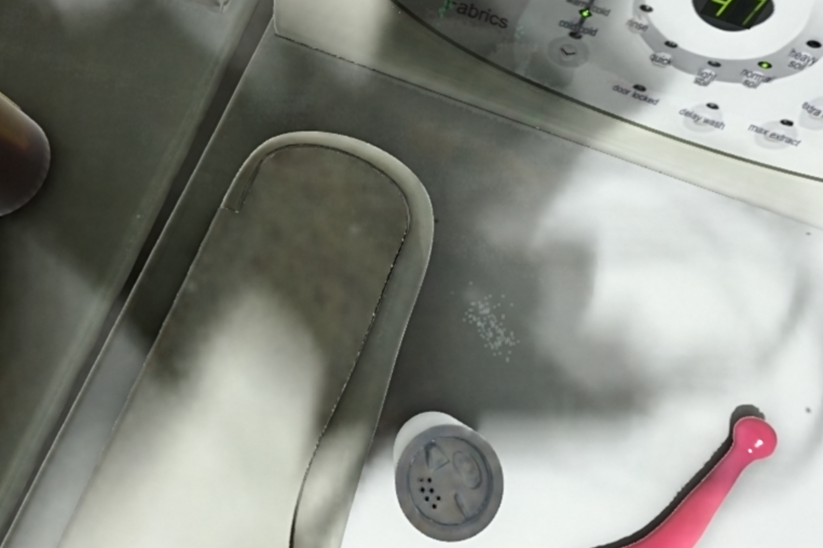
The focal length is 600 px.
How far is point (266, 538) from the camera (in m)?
0.281
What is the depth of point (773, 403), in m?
0.317
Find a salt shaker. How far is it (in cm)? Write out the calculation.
Pixel: (440, 477)
Edges: (448, 415), (448, 542)
Apparent span = 542 - 415 = 127 px
Physical span: about 5.2 cm
Distance = focal length * physical span / apparent span = 600 * 5.2 / 127 = 24.6 cm
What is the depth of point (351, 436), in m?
0.303
